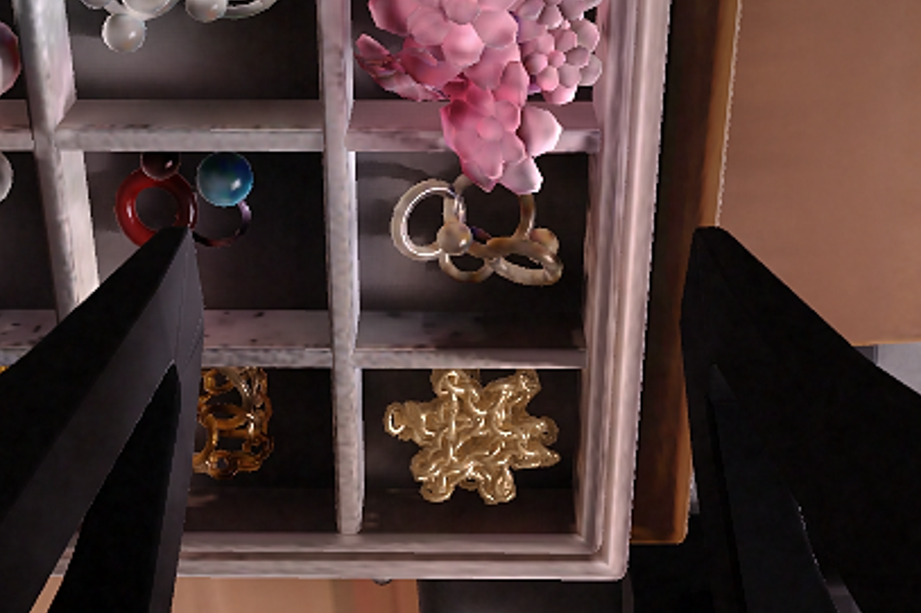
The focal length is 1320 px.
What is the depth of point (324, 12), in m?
0.232
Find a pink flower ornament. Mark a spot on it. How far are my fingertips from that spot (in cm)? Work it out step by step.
Where the fingertips would meet: pixel (442, 269), depth ≈ 14.2 cm
Pink flower ornament: pixel (489, 39), depth ≈ 22.4 cm
Forward = object depth - fingertip depth = 22.4 - 14.2 = 8.2 cm
Right of the fingertips ≈ 0.8 cm
Down from the fingertips ≈ -3.6 cm
Straight-line distance = √(forward² + right² + down²) = √(8.2² + 0.8² + (-3.6)²) = 9.0 cm
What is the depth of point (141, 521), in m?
0.126
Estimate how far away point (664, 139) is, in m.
0.263
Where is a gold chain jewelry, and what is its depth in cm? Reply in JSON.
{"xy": [451, 446], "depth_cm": 27.7}
